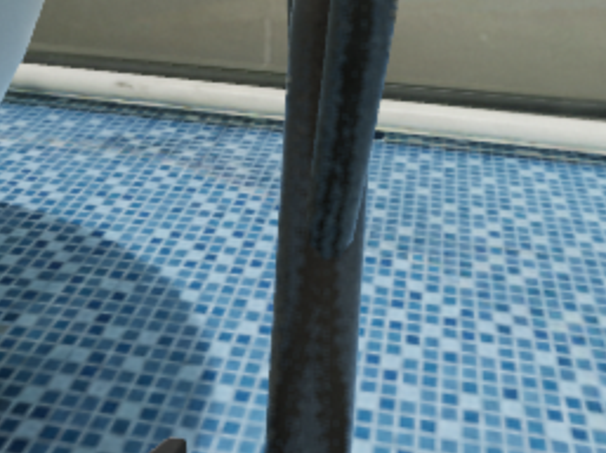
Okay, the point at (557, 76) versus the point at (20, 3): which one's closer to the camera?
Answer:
The point at (20, 3)
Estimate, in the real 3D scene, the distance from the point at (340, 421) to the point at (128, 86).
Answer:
About 69.4 centimeters
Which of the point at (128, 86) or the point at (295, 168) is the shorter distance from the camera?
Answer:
The point at (295, 168)
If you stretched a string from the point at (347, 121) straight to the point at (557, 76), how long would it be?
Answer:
About 82.4 centimeters
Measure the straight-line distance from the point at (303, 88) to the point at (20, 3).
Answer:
About 15.2 centimeters
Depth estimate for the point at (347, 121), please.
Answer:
About 6.5 centimeters
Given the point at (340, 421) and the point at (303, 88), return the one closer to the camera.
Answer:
The point at (303, 88)
